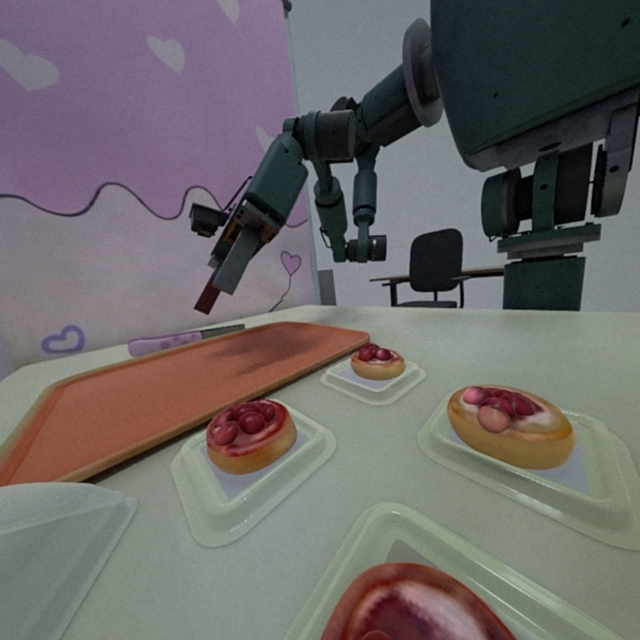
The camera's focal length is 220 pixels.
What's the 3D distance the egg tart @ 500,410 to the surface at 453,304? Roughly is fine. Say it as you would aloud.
one hundred ninety-eight centimetres

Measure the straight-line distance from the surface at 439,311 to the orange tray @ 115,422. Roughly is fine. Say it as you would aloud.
forty-six centimetres

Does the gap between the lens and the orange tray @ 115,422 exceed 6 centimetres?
yep

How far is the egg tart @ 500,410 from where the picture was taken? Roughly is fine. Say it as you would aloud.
nine centimetres

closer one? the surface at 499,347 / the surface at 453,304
the surface at 499,347

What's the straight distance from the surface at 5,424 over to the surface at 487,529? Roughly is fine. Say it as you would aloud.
thirty-three centimetres

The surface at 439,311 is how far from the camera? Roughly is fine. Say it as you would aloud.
forty-one centimetres

